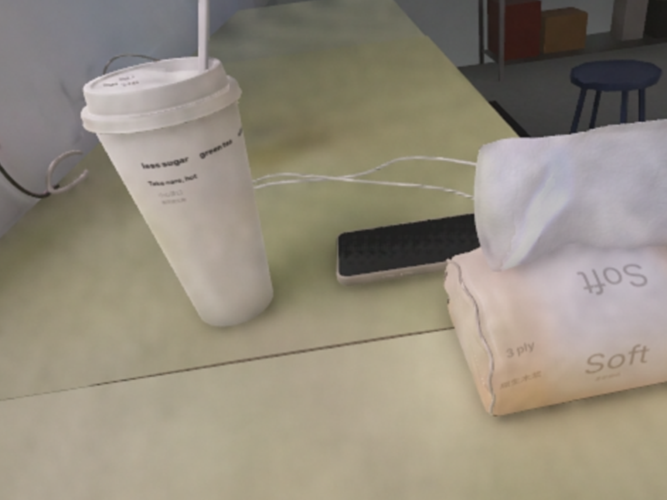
Q1. In this picture, how far from the camera is pixel <354, 332>?
A1. approximately 355 mm

Q2. Quick one: pixel <70, 269> or pixel <232, 162>, which is farther out from the camera?
A2. pixel <70, 269>

Q3. Assess if pixel <139, 485> is at a larger distance from the camera than pixel <325, 344>. (Y/N)
A3. N

Q4. In this picture, how far from the camera is the white paper cup at <210, 231>?
A4. approximately 335 mm

